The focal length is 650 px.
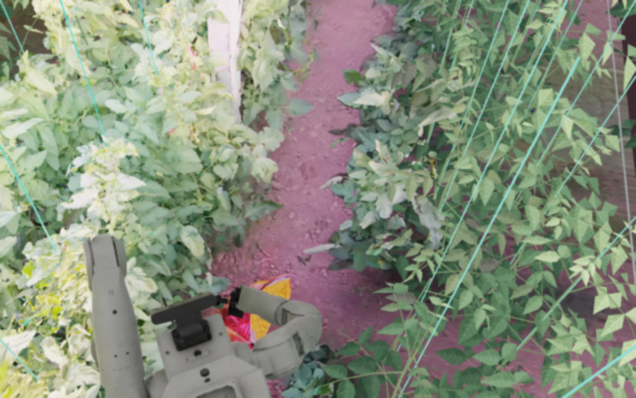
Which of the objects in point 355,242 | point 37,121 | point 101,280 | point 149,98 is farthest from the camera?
point 355,242

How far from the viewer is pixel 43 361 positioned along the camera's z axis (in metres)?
1.764

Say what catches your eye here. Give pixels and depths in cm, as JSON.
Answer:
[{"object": "green tomato plant", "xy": [205, 108], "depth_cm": 244.0}]

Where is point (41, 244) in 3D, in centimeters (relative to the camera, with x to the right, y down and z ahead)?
(-80.4, 13.1, 188.3)

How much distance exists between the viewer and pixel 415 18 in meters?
3.234

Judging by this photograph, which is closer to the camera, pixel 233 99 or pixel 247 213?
pixel 233 99

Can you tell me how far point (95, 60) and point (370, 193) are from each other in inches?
52.33

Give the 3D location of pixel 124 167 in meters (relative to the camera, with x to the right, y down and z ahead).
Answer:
(-0.663, -0.106, 2.217)

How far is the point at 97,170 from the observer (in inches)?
76.32

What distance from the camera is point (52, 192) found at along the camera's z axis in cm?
231.2

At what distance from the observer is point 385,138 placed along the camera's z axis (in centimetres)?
290.9

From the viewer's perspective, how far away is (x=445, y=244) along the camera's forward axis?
2795mm

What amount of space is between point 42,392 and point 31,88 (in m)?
1.056

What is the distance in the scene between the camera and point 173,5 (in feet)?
7.314

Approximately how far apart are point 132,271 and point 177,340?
0.410 metres

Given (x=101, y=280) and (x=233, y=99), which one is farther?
(x=233, y=99)

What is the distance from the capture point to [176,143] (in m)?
2.236

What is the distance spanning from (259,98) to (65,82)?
101.9 centimetres
